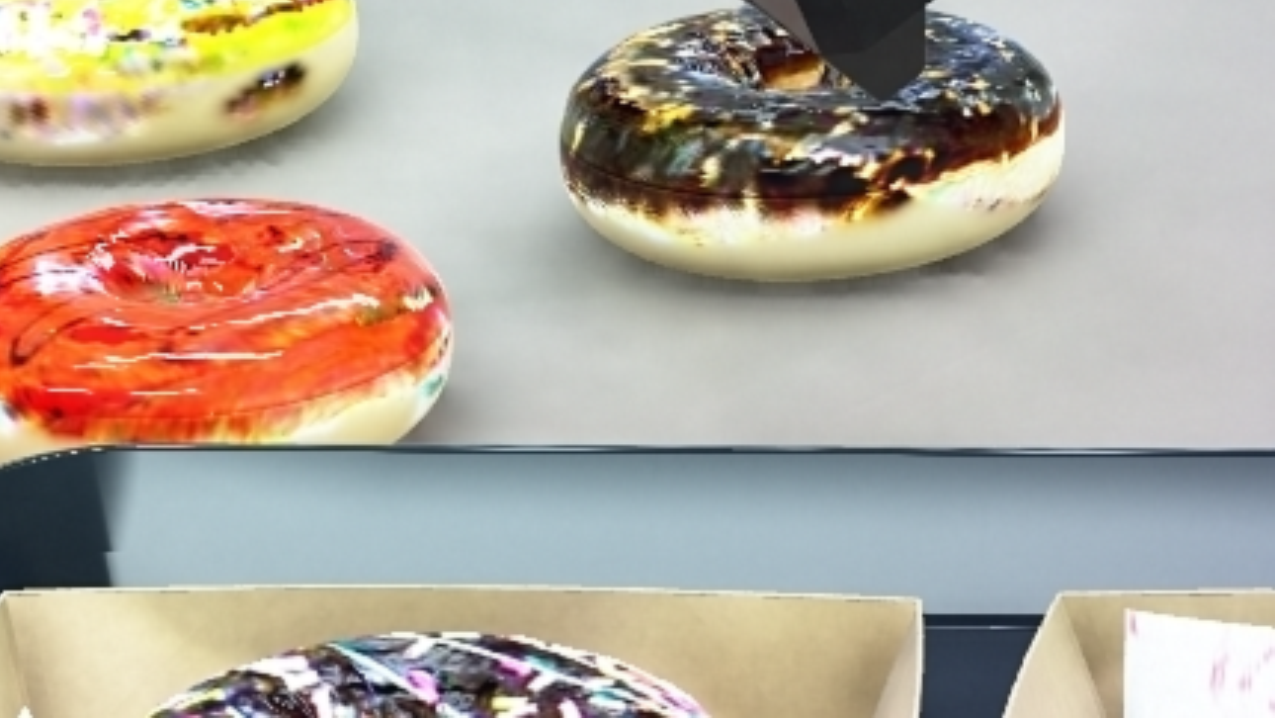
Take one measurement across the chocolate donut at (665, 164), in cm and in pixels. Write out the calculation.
Actual span ≈ 9.4 cm
Opposite edges: (561, 143), (1064, 143)
Span in the image = 1064 - 561 = 503 px
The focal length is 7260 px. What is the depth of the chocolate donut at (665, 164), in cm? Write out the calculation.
Distance from the camera = focal length · actual span / span in the image = 7260 · 9.4 / 503 = 135.7 cm
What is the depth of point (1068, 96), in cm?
144.5
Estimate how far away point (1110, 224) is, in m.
1.370
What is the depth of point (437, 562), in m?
1.193
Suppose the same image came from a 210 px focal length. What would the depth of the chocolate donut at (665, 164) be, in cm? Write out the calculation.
Distance from the camera = focal length · actual span / span in the image = 210 · 9.4 / 503 = 3.9 cm
